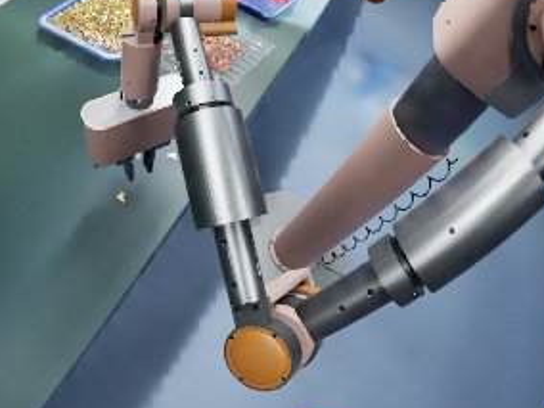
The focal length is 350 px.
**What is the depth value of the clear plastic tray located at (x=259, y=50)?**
795 mm

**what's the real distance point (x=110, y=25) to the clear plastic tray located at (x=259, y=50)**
360 mm

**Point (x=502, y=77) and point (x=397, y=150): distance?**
300 mm

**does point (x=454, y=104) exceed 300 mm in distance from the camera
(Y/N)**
Y

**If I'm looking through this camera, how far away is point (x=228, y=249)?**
264 mm

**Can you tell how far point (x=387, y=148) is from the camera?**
747 mm

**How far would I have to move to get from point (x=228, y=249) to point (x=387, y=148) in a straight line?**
583 mm

